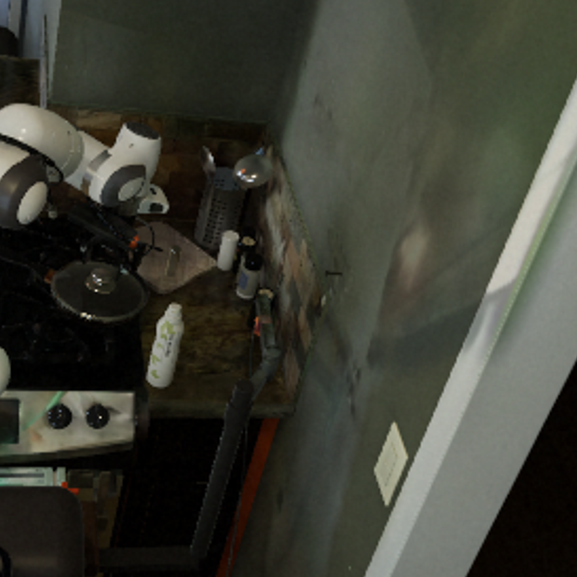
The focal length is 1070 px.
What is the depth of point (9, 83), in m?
2.64
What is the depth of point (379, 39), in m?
1.92
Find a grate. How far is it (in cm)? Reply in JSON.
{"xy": [5, 292], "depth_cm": 220.1}
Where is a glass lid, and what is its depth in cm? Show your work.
Location: (110, 303)
Endpoints: (52, 291), (143, 291)
Size in the image = 143 - 52 = 91 px
Actual size ≈ 18.8 cm
Distance = focal length · actual size / size in the image = 1070 · 18.8 / 91 = 221.1 cm
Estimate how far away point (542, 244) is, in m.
1.31
